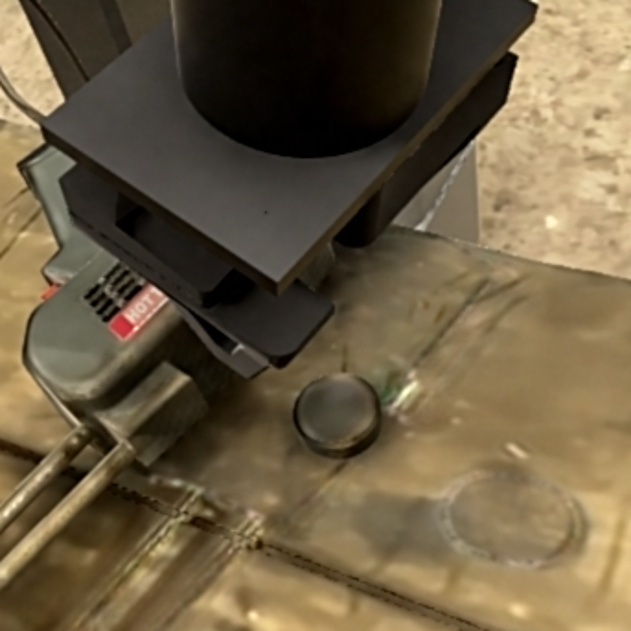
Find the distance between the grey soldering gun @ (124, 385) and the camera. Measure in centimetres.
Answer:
35.7 centimeters
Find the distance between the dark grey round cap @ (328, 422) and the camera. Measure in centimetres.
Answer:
37.6 centimeters
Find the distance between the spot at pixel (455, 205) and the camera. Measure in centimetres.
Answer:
135.7 centimeters
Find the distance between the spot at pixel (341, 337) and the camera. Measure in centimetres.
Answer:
41.2 centimeters
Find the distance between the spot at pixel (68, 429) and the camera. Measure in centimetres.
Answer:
40.7 centimeters
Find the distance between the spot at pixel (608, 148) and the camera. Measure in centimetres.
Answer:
163.1 centimeters
